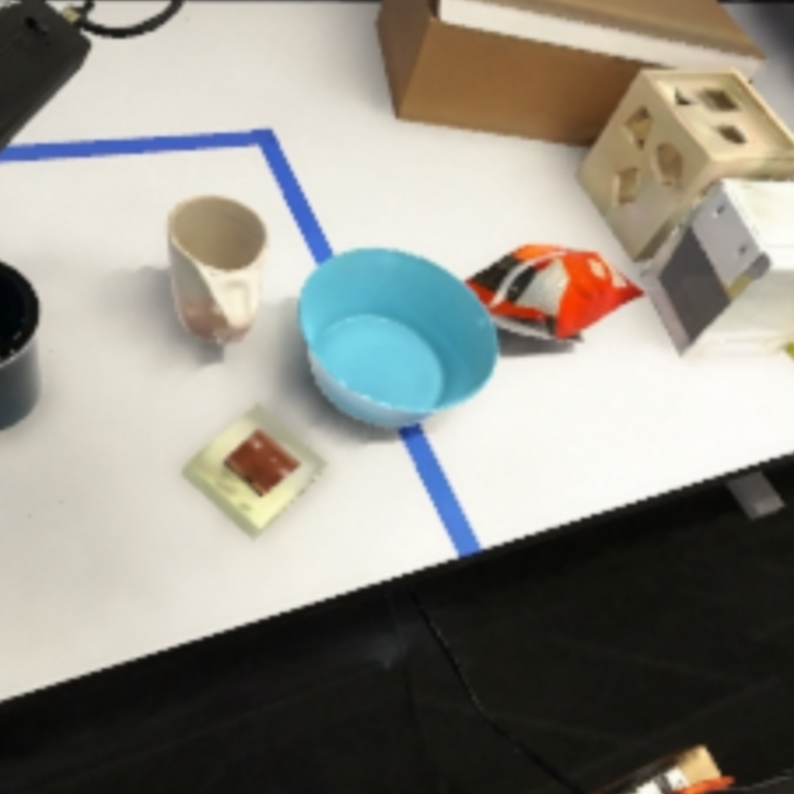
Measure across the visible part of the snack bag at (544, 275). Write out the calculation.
Real size ≈ 10.5 cm
Opposite edges: (522, 245), (584, 330)
Size in pixels = sqrt((584 - 522)^2 + (330 - 245)^2) = 105 px
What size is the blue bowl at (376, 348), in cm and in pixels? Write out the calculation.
Real size ≈ 16.2 cm
Opposite edges: (357, 248), (433, 415)
Size in pixels = sqrt((433 - 357)^2 + (415 - 248)^2) = 183 px
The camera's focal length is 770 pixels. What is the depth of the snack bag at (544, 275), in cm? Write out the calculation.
Distance = focal length * real size / size in pixels = 770 * 10.5 / 105 = 77.0 cm
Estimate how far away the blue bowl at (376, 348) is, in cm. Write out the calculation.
Distance = focal length * real size / size in pixels = 770 * 16.2 / 183 = 68.2 cm
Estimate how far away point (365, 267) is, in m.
0.69
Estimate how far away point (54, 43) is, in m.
0.40
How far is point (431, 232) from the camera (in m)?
0.82
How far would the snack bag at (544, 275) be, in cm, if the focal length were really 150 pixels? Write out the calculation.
Distance = focal length * real size / size in pixels = 150 * 10.5 / 105 = 15.0 cm
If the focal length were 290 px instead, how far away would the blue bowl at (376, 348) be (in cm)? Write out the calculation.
Distance = focal length * real size / size in pixels = 290 * 16.2 / 183 = 25.7 cm
